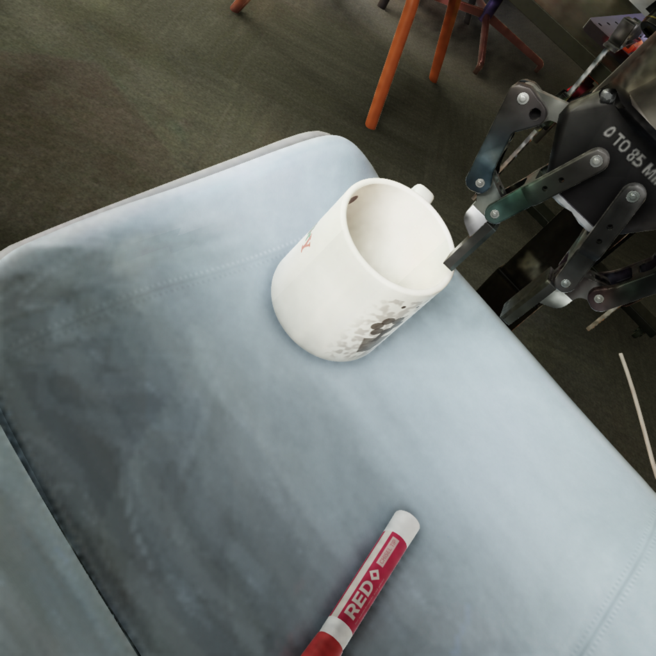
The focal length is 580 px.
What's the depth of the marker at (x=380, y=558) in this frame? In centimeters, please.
34.4 cm
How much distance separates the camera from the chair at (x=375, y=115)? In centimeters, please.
175.5 cm
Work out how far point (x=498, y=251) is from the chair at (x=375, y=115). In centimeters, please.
55.4 cm
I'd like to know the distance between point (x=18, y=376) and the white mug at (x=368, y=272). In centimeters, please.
20.7 cm
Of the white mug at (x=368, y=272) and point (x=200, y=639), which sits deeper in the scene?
The white mug at (x=368, y=272)
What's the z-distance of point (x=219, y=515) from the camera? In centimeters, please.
33.0 cm
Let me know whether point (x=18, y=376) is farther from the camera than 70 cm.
No
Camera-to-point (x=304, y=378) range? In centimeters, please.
40.8 cm
